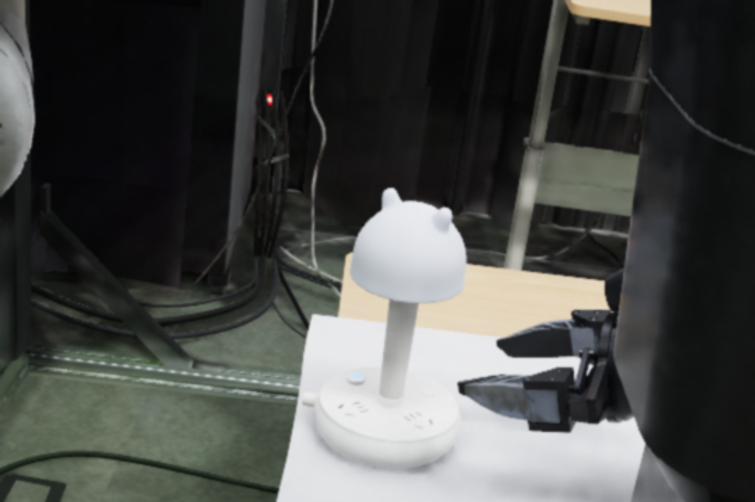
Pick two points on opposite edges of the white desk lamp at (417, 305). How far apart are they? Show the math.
Real size: about 20.7 cm
Endpoints: (364, 463), (450, 210)
Size in the image = sqrt((450 - 364)^2 + (463 - 210)^2) = 267 px
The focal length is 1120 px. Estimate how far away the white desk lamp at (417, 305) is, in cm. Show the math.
Depth = focal length * real size / size in the image = 1120 * 20.7 / 267 = 86.8 cm
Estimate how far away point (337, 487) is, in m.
0.841
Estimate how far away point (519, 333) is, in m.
0.896
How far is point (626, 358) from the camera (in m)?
0.446
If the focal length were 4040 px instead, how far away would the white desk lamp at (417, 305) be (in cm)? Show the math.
Depth = focal length * real size / size in the image = 4040 * 20.7 / 267 = 313.2 cm
